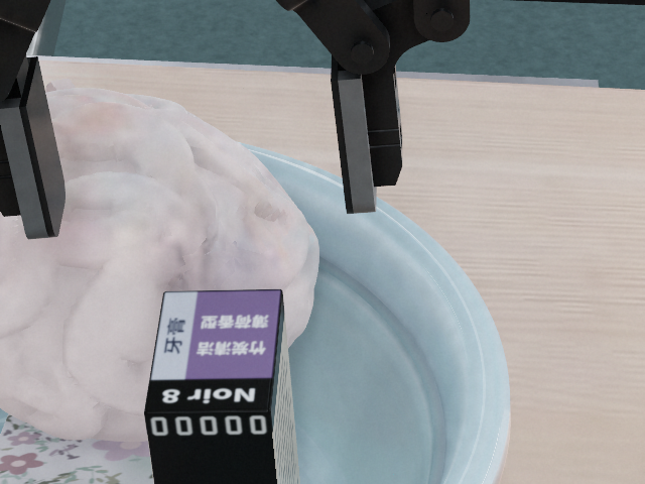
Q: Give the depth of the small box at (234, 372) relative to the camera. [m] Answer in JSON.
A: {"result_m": 0.589}
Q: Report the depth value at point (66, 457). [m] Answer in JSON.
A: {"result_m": 0.649}
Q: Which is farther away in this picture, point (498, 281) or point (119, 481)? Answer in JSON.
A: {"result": "point (498, 281)"}
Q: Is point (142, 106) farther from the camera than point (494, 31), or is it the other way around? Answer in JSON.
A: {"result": "point (494, 31)"}
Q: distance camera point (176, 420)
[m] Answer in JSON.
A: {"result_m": 0.580}
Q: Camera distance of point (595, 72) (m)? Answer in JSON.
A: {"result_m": 2.207}
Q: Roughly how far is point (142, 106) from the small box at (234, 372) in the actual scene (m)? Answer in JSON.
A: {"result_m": 0.095}
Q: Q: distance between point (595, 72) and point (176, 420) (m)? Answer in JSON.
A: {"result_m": 1.662}
